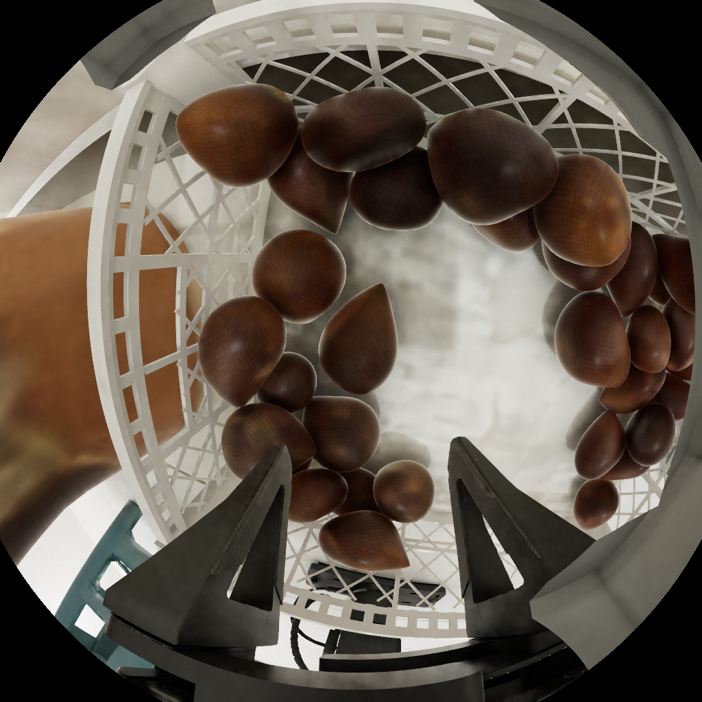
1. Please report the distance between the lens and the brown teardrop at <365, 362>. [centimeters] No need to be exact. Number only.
14
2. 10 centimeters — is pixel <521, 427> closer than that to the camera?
no
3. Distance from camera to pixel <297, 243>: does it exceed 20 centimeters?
no
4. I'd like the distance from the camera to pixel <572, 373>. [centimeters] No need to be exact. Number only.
13
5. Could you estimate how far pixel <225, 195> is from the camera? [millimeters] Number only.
129
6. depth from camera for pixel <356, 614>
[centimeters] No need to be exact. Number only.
23
